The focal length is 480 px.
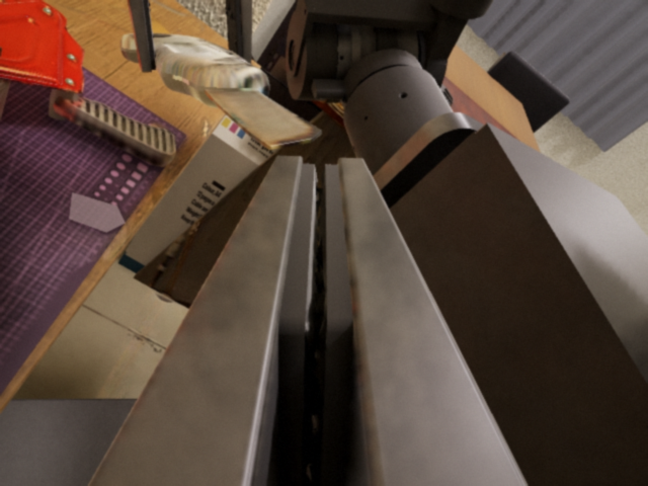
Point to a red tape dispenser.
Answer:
(27, 45)

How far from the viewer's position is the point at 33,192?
1.384 feet

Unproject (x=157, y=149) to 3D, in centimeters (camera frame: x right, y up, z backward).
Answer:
(-17.6, 9.9, -50.8)

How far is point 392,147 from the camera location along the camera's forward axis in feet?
1.239

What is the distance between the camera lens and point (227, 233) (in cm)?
115.3

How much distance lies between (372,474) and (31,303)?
0.412 metres

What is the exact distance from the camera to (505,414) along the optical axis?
22.2 centimetres

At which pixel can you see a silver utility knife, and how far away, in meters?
[187, 71], 0.179 meters

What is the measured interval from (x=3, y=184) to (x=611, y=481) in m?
0.466

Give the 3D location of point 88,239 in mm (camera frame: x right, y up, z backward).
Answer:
(-209, 3, -427)

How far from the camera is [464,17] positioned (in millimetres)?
430

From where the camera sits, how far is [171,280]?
4.256 feet

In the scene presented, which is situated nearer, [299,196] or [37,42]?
[299,196]

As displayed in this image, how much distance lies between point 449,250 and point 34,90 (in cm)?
45.5

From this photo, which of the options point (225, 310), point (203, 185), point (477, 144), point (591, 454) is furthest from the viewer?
point (203, 185)

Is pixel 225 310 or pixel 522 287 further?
pixel 522 287

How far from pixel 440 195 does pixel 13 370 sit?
311 millimetres

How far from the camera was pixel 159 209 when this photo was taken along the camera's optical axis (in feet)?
3.815

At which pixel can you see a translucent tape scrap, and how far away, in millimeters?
(89, 209), 444 millimeters

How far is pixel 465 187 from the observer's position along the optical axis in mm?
265
